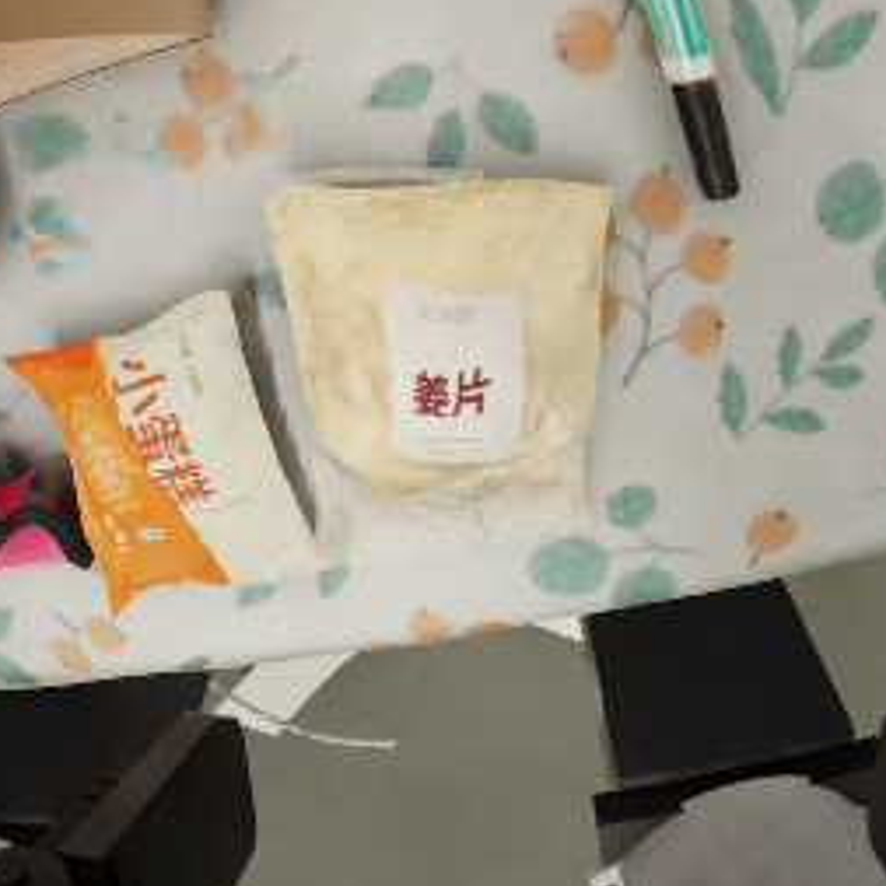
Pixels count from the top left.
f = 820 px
What would you say the width of the clear snack bag at column 386, row 302 is?
Approx. 10.3 centimetres.
please estimate depth for the clear snack bag at column 386, row 302
Approx. 24.9 centimetres.
